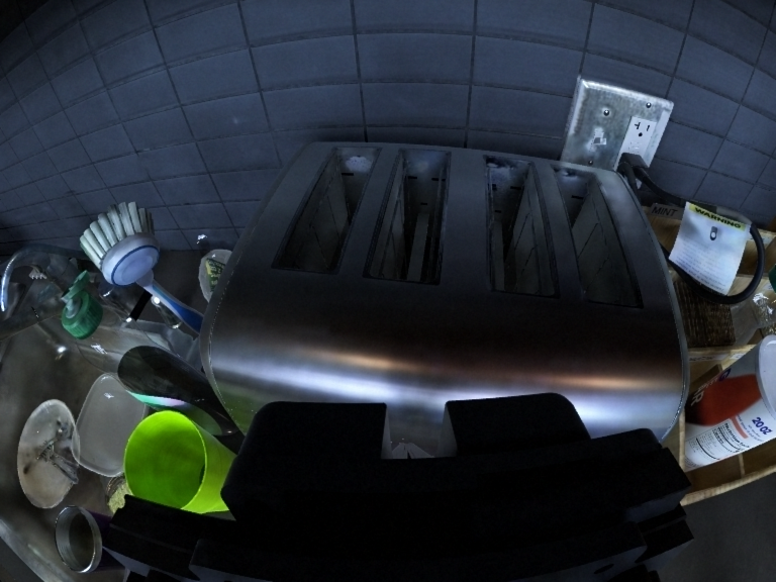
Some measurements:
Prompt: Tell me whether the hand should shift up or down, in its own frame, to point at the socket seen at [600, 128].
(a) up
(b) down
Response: (a) up

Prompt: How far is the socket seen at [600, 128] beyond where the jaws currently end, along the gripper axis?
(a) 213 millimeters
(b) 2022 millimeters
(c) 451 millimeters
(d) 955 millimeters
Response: (a) 213 millimeters

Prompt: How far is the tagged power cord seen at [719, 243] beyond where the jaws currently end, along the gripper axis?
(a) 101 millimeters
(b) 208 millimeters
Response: (a) 101 millimeters

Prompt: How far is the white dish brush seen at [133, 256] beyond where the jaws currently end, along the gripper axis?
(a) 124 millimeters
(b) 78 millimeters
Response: (b) 78 millimeters

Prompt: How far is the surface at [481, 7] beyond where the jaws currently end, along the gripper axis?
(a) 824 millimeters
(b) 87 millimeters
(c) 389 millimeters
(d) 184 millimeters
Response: (d) 184 millimeters

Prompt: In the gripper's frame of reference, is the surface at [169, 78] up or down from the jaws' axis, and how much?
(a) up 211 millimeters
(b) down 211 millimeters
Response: (a) up 211 millimeters

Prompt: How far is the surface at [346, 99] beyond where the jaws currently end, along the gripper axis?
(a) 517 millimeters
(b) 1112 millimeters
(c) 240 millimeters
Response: (c) 240 millimeters

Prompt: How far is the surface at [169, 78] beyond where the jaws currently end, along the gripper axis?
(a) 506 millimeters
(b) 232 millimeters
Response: (b) 232 millimeters

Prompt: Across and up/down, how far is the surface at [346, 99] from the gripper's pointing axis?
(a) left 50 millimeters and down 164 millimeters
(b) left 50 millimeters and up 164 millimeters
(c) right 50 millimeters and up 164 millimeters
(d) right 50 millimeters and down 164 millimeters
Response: (b) left 50 millimeters and up 164 millimeters

